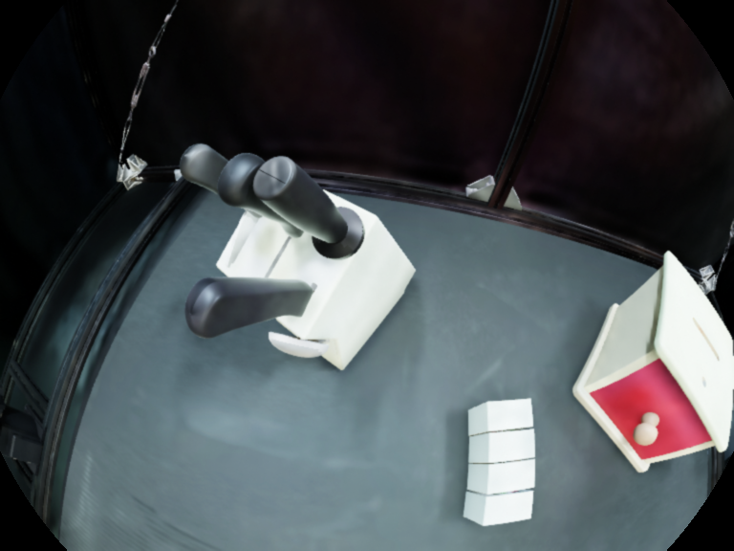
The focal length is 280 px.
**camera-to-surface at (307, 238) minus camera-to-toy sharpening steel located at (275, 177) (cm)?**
5.7 cm

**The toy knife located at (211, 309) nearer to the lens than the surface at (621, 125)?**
Yes

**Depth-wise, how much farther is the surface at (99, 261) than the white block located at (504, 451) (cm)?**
11.8 cm

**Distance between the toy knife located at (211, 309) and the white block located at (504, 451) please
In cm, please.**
18.8 cm

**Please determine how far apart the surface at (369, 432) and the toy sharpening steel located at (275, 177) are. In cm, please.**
18.7 cm

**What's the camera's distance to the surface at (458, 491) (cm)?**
15.9 cm

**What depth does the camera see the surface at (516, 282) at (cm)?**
27.4 cm

